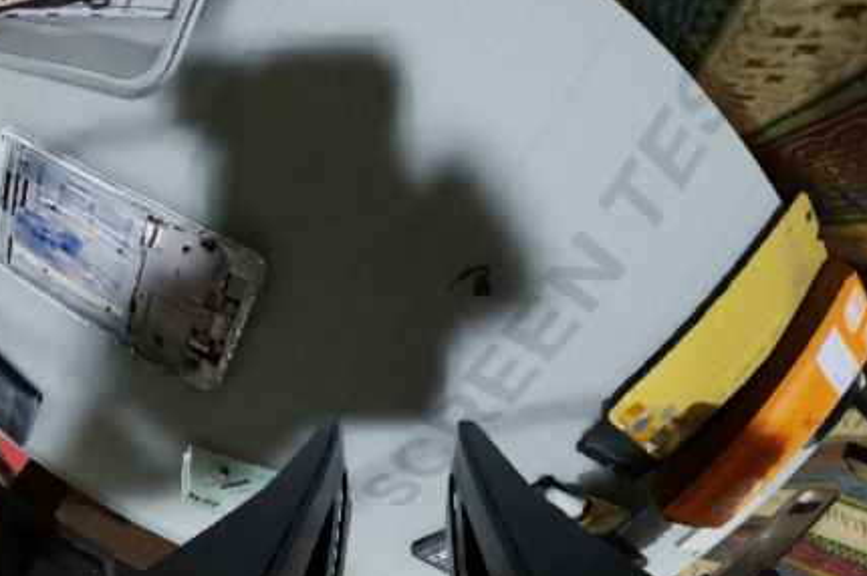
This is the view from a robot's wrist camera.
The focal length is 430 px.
**Question:** Work out how far the orange rectangular package at (793,397) is from the camera's viewpoint.
Options: 5.7 in | 3.0 in
**Answer:** 5.7 in

**Question:** Does the TCP fall short of the surface at (426,325) after 4 in along its heading?
Options: Yes | No
**Answer:** No

**Question:** What planar move lines the claw up with the orange rectangular package at (793,397), no forward motion?
Options: 8.0 in right, then 1.6 in up | 8.0 in left, then 1.6 in up | 8.0 in right, then 1.6 in down | 8.0 in left, then 1.6 in down
**Answer:** 8.0 in right, then 1.6 in down

**Question:** What is the separation between the fingertips and the surface at (654,458)?
Options: 15.0 in | 7.2 in | 31.4 in | 65.7 in
**Answer:** 7.2 in

**Question:** Determine whether the gripper is lined up with the surface at (426,325) to a tolerance of 1 in.
Options: Yes | No
**Answer:** Yes

**Question:** The surface at (751,393), relative to the gripper: left side or right side?
Options: right | left
**Answer:** right

**Question:** In the approach direction, what's the distance between the fingertips and the surface at (751,393)?
Options: 1.2 in | 2.3 in
**Answer:** 2.3 in

